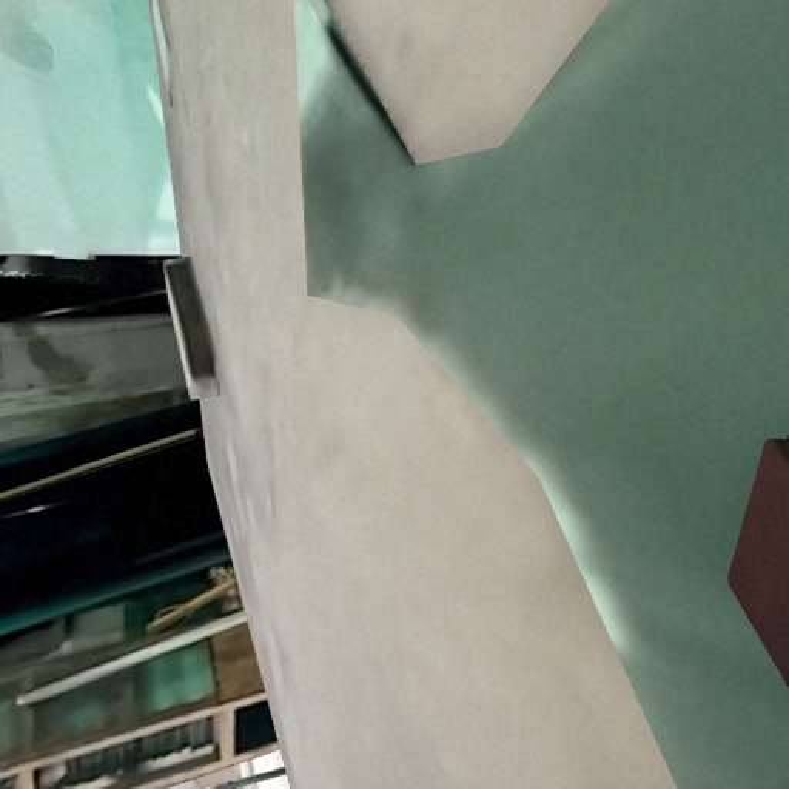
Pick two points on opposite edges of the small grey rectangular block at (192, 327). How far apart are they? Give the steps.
Real span ≈ 3.2 cm
Edges: (175, 331), (207, 324)
Span in pixels = √((207 - 175)² + (331 - 324)²) = 33 px
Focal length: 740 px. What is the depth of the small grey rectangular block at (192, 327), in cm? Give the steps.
Depth = focal length × real span / span in pixels = 740 × 3.2 / 33 = 71.8 cm
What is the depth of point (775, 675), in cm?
8.8
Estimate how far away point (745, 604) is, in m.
0.08
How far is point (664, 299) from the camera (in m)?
0.10
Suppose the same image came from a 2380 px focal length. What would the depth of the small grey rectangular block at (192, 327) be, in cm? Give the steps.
Depth = focal length × real span / span in pixels = 2380 × 3.2 / 33 = 230.8 cm
